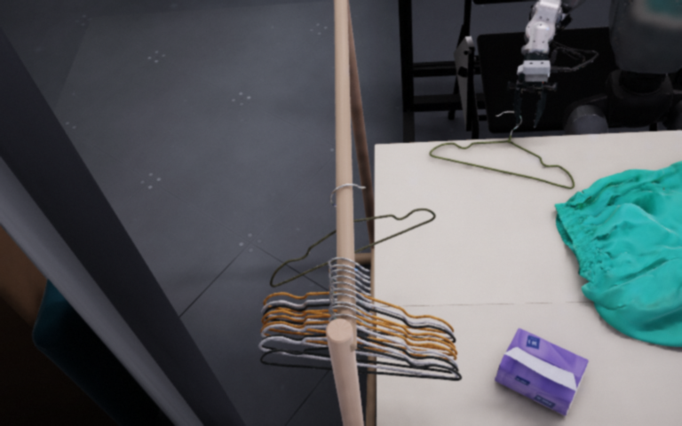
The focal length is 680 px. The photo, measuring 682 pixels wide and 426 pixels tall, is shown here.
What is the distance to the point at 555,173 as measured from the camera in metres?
1.373

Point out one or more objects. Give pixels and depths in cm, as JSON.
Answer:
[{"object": "wooden clothes rack", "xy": [345, 84], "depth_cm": 111.9}, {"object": "small purple tissue pack", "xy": [543, 364], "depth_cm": 105.3}]

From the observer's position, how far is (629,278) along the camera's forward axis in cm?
115.7

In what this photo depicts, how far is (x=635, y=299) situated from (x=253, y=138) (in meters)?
1.741

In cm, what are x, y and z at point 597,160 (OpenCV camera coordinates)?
(52.0, -10.7, 138.2)

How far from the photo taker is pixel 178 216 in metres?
2.413

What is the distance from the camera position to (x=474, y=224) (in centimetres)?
131.8

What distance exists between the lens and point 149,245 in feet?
7.706

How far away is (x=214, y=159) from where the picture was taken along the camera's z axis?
8.399 ft

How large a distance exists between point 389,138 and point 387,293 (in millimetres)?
1357

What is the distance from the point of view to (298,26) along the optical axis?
2.985 meters

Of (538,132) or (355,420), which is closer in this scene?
(355,420)

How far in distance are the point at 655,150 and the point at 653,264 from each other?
12.54 inches

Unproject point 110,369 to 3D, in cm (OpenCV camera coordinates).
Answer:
(-55.9, 38.0, 165.2)

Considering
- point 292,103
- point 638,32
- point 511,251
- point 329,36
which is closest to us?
point 511,251

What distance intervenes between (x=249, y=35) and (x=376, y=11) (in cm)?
57.1

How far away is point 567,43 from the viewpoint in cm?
206.8

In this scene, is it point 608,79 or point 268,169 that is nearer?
point 608,79
